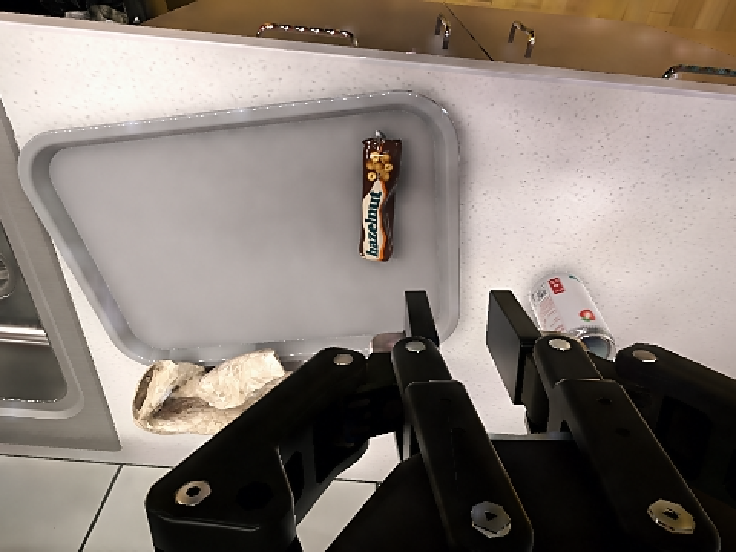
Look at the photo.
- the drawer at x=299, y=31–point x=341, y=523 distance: 0.656 m.
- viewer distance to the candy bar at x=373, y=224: 0.459 m.
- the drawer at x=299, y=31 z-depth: 0.497 m.
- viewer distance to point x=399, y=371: 0.113 m.
